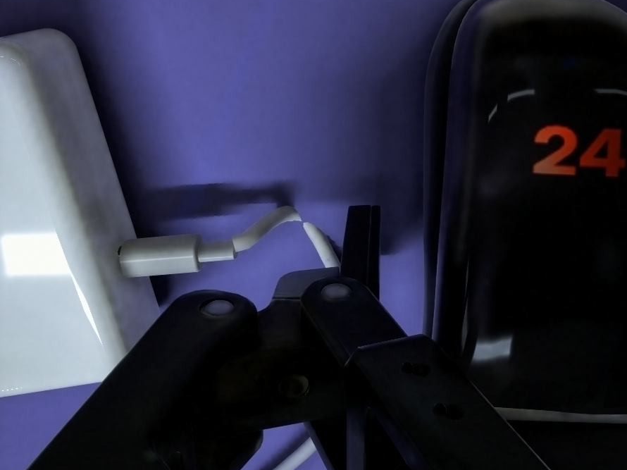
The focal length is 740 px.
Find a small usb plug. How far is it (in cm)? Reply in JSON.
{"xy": [179, 255], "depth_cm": 15.6}
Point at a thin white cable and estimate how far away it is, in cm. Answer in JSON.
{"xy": [249, 238], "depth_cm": 15.8}
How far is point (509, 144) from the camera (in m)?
0.116
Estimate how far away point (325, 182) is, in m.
0.171
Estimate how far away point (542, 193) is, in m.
0.115
